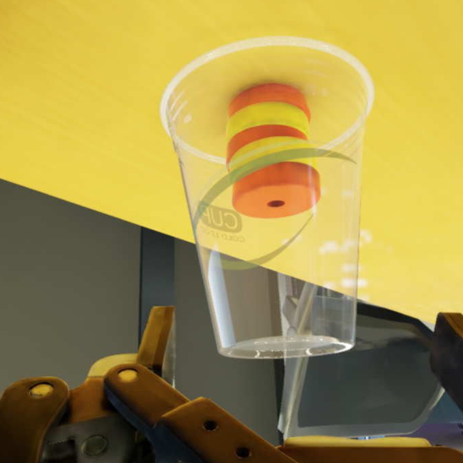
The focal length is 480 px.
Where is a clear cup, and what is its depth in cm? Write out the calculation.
Location: (248, 214)
Edges: (267, 36), (267, 358)
Size in pixels = 358 - 36 = 322 px
Actual size: about 12.6 cm
Depth = focal length * actual size / size in pixels = 480 * 12.6 / 322 = 18.8 cm
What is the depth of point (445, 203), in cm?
32.9
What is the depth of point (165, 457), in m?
0.092
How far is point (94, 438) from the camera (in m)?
0.114
